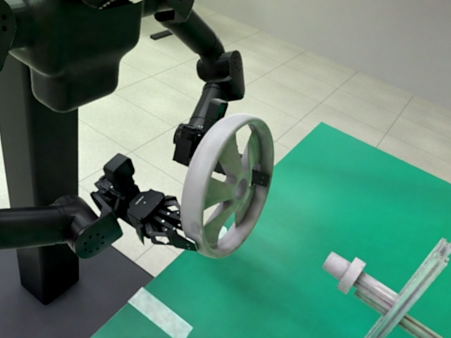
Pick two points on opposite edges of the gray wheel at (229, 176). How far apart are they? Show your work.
True size ≈ 27.5 cm
Edges: (203, 255), (250, 114)
Size in pixels = √((250 − 203)² + (255 − 114)²) = 149 px
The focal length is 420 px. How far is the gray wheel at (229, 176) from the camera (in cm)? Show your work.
Distance = focal length × true size ÷ size in pixels = 420 × 27.5 ÷ 149 = 77.5 cm
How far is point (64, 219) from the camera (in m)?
0.793
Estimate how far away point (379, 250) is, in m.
1.207
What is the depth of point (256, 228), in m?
1.187
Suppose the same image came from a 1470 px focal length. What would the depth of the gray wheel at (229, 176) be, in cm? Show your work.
Distance = focal length × true size ÷ size in pixels = 1470 × 27.5 ÷ 149 = 271.3 cm
